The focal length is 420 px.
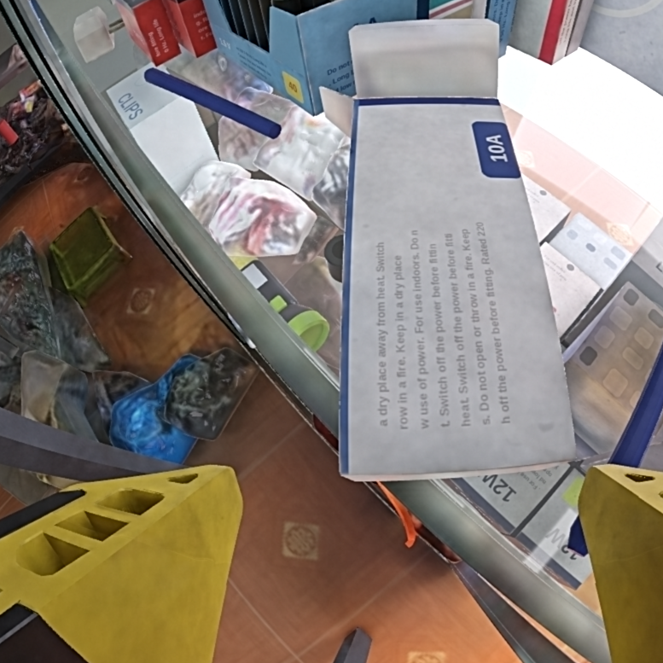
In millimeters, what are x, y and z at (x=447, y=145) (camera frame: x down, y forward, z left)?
(-64, 131, -38)

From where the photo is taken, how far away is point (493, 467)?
9.1cm

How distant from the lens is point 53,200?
4.845 feet

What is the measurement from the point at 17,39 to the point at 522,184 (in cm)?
47.1

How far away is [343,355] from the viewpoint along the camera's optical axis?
10.8 cm

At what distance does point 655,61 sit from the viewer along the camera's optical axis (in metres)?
0.154

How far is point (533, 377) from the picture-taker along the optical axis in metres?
0.097

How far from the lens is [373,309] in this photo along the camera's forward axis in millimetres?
111

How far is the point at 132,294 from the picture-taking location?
1195mm

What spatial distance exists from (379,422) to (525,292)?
5.3cm

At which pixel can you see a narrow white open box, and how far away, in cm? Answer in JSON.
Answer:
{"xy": [418, 323], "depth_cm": 10.7}

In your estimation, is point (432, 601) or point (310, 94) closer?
point (310, 94)

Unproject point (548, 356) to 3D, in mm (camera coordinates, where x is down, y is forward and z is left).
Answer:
(7, 98, -55)

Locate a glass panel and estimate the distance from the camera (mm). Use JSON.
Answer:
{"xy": [29, 56], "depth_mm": 292}

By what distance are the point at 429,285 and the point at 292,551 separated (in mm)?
904

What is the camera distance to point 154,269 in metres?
1.218

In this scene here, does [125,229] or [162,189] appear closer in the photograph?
[162,189]

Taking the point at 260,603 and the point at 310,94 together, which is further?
the point at 260,603

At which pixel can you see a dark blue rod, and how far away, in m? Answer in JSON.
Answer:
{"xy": [653, 412], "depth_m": 0.102}
